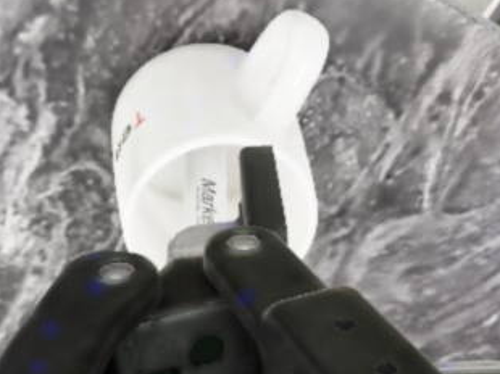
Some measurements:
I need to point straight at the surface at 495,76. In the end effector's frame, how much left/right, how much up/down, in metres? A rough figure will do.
0.11 metres to the right; 0.08 metres down

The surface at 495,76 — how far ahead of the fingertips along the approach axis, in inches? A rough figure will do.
12 inches

